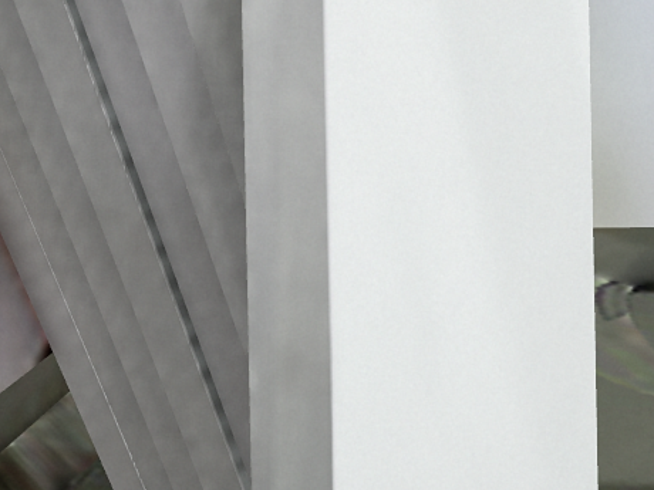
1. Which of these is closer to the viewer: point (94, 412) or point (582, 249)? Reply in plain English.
Between point (94, 412) and point (582, 249), the one more in the foreground is point (582, 249).
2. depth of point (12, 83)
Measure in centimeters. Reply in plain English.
The estimated depth of point (12, 83) from the camera is 21.5 cm.
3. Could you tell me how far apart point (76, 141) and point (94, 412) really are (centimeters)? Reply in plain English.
As the crow flies, point (76, 141) to point (94, 412) is 9.9 cm.
